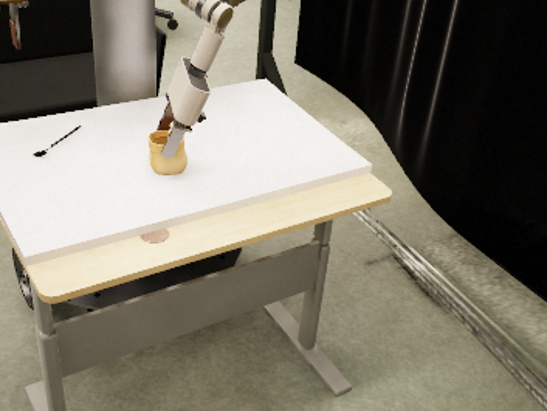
Please estimate how far the spot at pixel (x=543, y=73) lies from the spot at pixel (x=479, y=115). In cm, please.
Approximately 29 centimeters
depth of the spot at pixel (x=473, y=129)
In cm, please.
Approximately 251 centimeters
Depth order question: does the spot at pixel (x=383, y=362) come after the spot at pixel (x=402, y=182) going away from the camera? Yes or no?
No
how far apart the spot at pixel (x=533, y=304) and the spot at pixel (x=134, y=306)
In cm, please.
Approximately 141 centimeters
Judge whether the spot at pixel (x=134, y=306) lies more than 100 centimeters away from the camera. Yes or no?
Yes
Checking: how far is the spot at pixel (x=543, y=73) from my camera right now? In cm, please.
Approximately 222 centimeters
